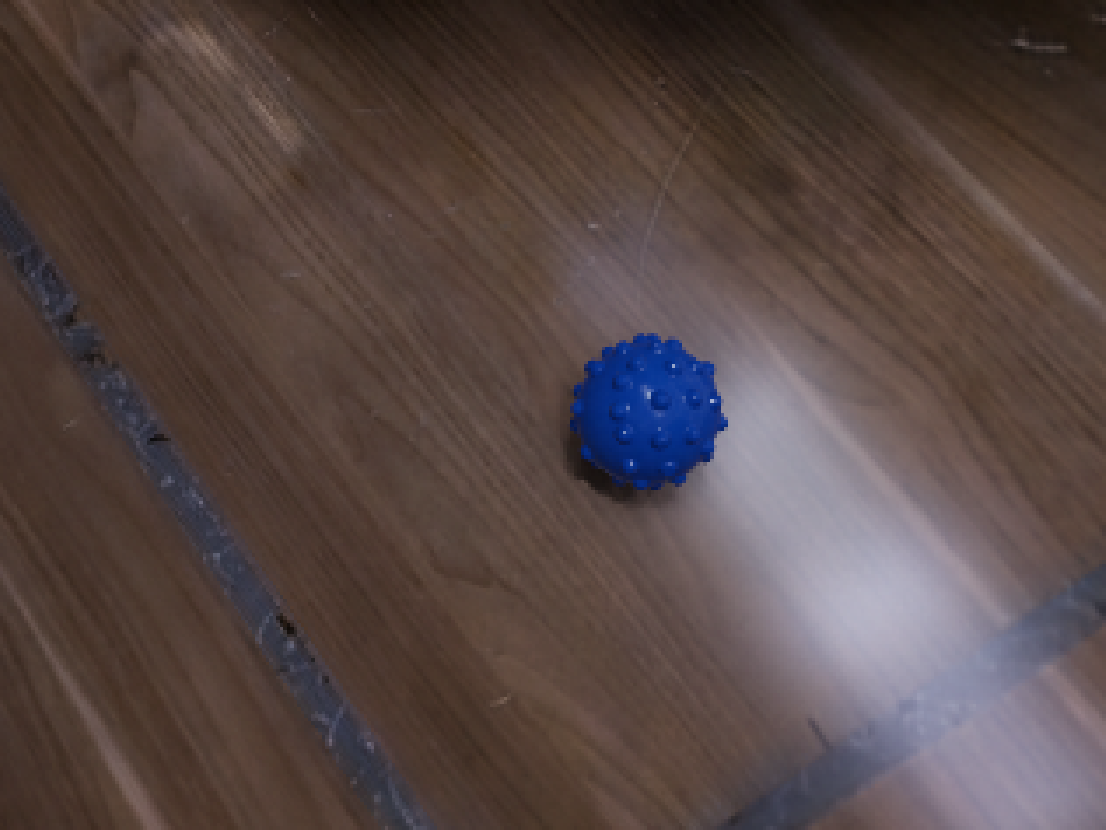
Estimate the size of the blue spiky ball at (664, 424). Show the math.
Real size ≈ 6.1 cm
Edge pixels: (584, 371), (713, 457)
Size in pixels = √((713 − 584)² + (457 − 371)²) = 155 px
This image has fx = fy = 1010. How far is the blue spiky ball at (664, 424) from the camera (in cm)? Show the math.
Depth = focal length × real size ÷ size in pixels = 1010 × 6.1 ÷ 155 = 39.7 cm
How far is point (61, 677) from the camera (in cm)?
48.3
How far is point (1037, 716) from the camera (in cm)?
38.6
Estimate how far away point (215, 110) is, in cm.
51.3
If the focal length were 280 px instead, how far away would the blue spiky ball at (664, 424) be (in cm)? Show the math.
Depth = focal length × real size ÷ size in pixels = 280 × 6.1 ÷ 155 = 11.0 cm
